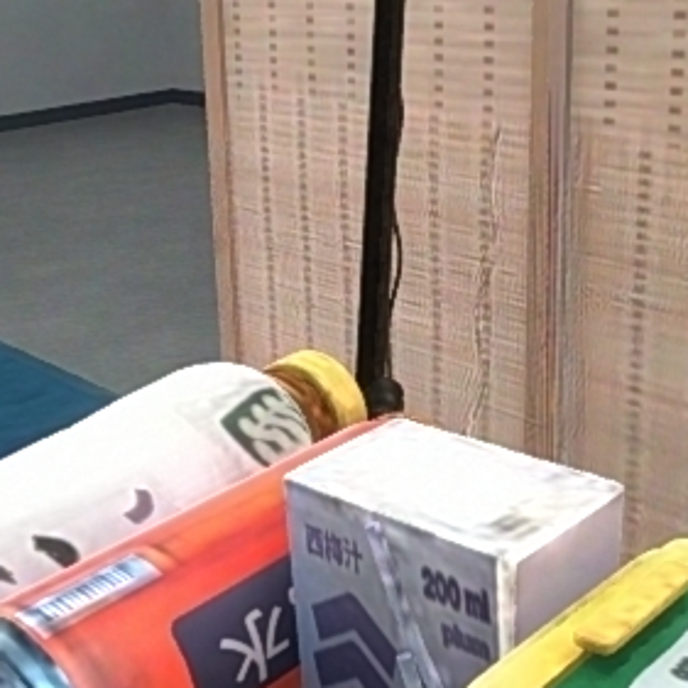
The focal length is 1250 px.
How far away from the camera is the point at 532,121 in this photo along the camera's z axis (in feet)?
3.54

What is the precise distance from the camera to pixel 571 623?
237 millimetres

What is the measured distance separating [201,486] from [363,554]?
0.10 metres

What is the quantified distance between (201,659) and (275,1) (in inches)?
43.18

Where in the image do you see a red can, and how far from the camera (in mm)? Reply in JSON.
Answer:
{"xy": [42, 669], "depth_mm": 265}

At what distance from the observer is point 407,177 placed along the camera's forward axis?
1.22 meters

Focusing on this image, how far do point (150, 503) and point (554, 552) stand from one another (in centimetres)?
13.2

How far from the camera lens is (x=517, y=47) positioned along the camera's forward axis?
108.1 centimetres

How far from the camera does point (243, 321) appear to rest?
1495 mm

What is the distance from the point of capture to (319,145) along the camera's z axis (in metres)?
1.30

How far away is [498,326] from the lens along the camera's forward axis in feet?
3.89

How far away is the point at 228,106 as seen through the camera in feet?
4.59

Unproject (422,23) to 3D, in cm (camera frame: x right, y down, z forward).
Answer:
(7.3, -29.8, 115.2)

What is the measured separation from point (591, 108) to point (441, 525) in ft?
2.74

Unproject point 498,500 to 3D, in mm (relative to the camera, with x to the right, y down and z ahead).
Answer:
(33, 33, 267)
